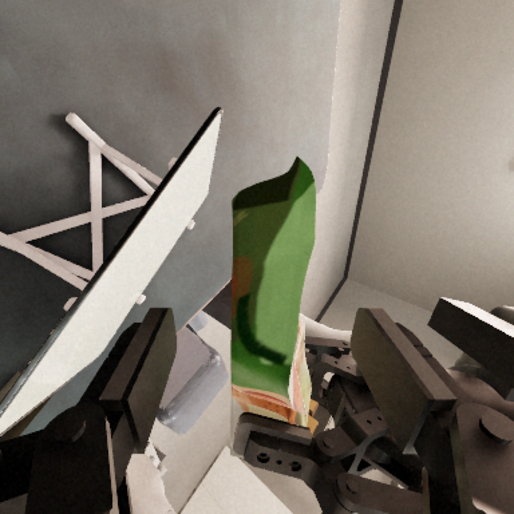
Input: What left/right and up/down correction puts pixel (248, 200) dead ahead of the jaws? No need to be exact.
Output: 0.01 m left / 0.04 m up
Input: By how much, and which way, is the white board at (27, 390) off to the side of the gripper? No need to be exact.
Output: 0.16 m left
Input: Shift needed to aim at pixel (309, 234), excluding any forward motion? No need to be exact.
Output: 0.02 m right / 0.03 m up
Input: Still short of the white board at (27, 390) after the jaws advance 0.03 m straight ahead?
Output: Yep
Input: Forward gap along the gripper's axis between gripper tips and pixel (309, 234)? No need to be exact.
Output: Roughly 0.02 m
Input: how much further does the gripper need to advance to be level with pixel (248, 200)
No need to be exact.
Output: Roughly 0.03 m
Input: Based on the hand-eye camera, up or down to aim at the white board at (27, 390)?
Output: Down
